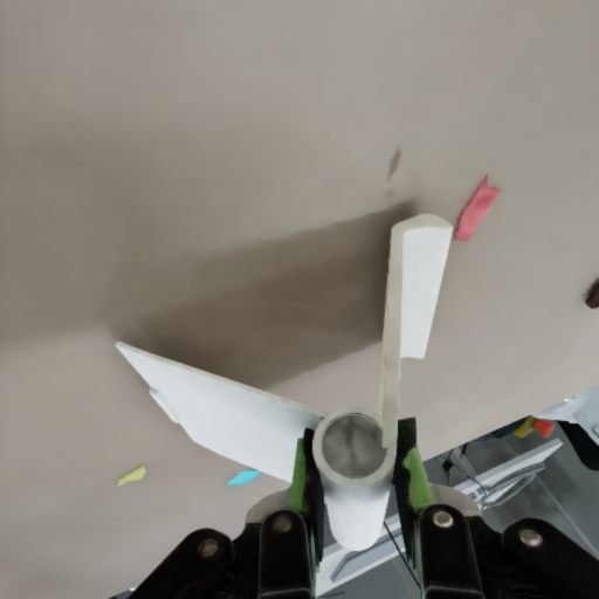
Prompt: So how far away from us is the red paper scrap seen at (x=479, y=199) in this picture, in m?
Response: Maybe 0.213m.

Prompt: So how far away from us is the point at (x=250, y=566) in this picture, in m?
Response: Maybe 0.107m.

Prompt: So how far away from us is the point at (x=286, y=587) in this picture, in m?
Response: Maybe 0.094m.

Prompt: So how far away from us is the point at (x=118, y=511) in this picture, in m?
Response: Maybe 0.293m.

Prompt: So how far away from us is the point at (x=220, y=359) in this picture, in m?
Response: Maybe 0.220m.

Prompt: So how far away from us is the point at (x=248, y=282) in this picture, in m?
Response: Maybe 0.189m.

